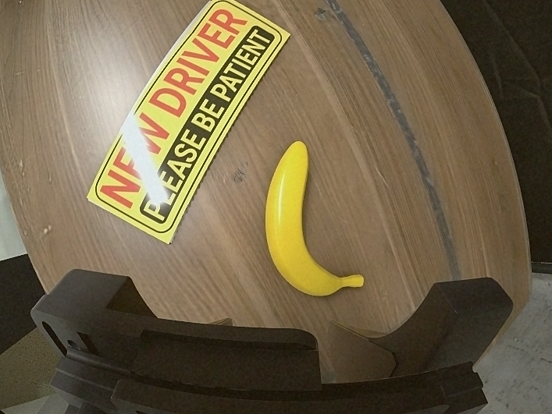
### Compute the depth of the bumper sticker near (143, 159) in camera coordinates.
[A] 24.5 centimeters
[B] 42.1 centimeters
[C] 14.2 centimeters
A

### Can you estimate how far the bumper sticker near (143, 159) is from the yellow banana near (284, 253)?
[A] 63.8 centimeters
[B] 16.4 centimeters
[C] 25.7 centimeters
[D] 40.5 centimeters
B

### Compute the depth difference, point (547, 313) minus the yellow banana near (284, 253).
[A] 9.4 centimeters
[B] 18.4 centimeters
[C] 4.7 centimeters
A

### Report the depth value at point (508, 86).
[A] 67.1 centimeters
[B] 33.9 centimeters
B

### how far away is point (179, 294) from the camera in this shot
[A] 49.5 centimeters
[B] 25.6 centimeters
B

